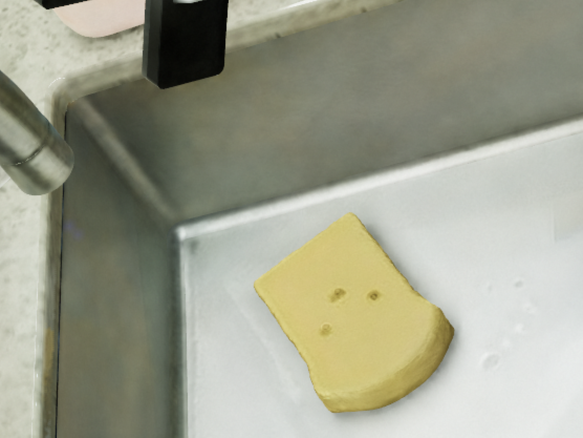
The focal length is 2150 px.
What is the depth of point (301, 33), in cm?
111.0
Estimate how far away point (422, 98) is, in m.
1.150
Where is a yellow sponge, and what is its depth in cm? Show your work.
Pixel: (368, 310)
Endpoints: (302, 358), (407, 281)
Span in pixels = √((407 − 302)² + (358 − 281)²) = 130 px
Physical span ≈ 6.8 cm
Depth = focal length × physical span / span in pixels = 2150 × 6.8 / 130 = 112.5 cm
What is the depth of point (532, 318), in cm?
111.0
